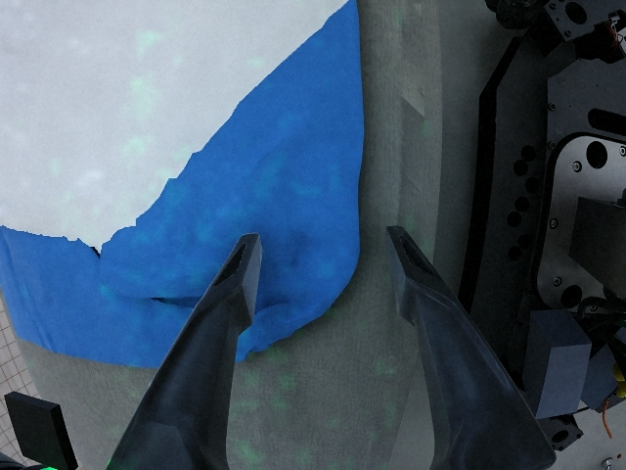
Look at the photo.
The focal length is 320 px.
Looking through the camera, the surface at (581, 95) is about 218 mm away.
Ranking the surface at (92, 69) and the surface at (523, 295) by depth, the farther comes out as the surface at (523, 295).
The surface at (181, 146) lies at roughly 111 mm from the camera.
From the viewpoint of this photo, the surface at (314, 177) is 105 mm away.
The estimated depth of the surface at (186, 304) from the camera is 125 mm.
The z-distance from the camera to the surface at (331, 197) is 106 mm.
